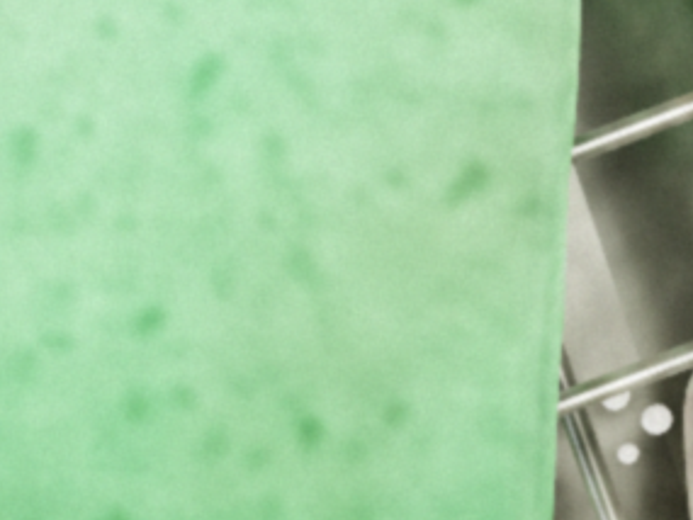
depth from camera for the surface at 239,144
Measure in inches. 6.9 in.
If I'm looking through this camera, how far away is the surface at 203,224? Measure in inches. 6.9 in.
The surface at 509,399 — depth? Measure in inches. 7.2 in.
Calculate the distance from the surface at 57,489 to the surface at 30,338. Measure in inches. 0.6 in.
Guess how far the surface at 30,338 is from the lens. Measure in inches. 7.0 in.
